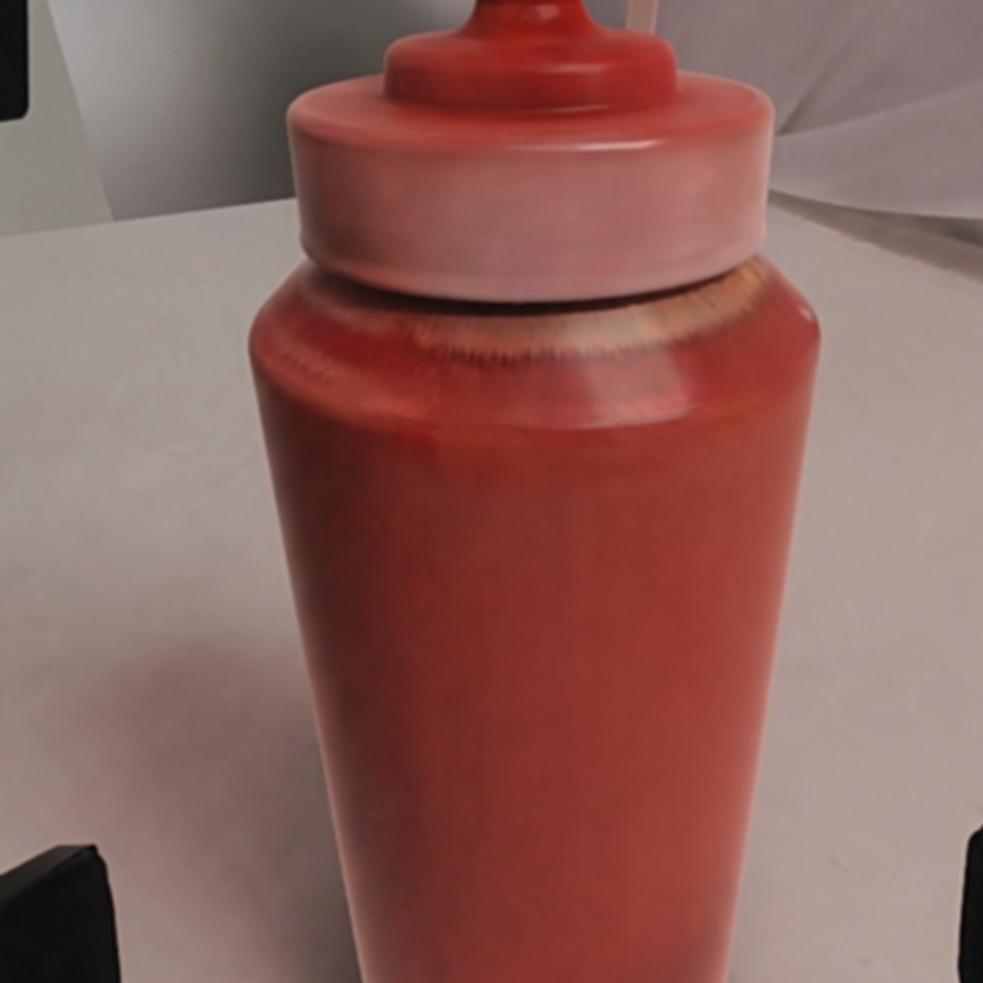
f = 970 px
### I'm teleoperating. How do I nudge the gripper in its own frame to get to the point at (432, 801) in centimetres? Digits only. Use signs: + is right and up and forward.
-1.4, 0.9, 1.0

### Along the viewing direction, how far away is the point at (219, 439) in centimetres? Digits only.
42.0

### Left or right: which way must the jaws travel to line up with the point at (219, 439)?
left

